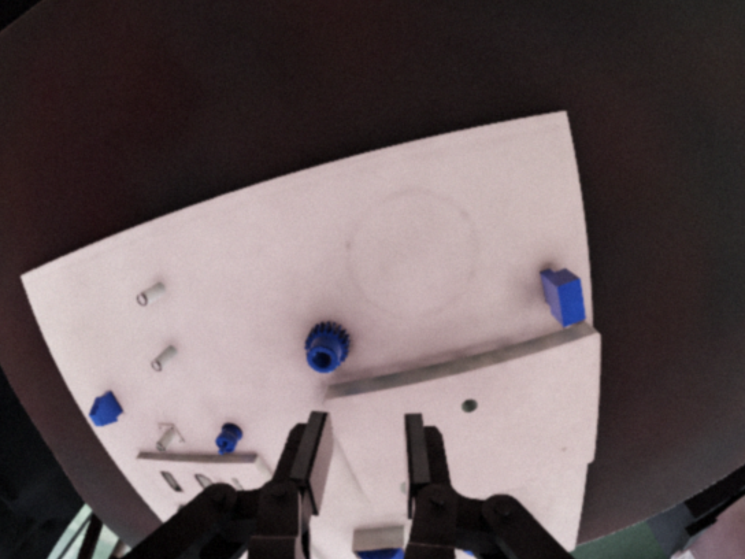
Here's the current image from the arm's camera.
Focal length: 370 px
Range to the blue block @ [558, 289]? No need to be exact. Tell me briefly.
It's roughly 0.15 m from the lens.
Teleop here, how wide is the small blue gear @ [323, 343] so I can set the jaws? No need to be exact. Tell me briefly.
Roughly 0.02 m.
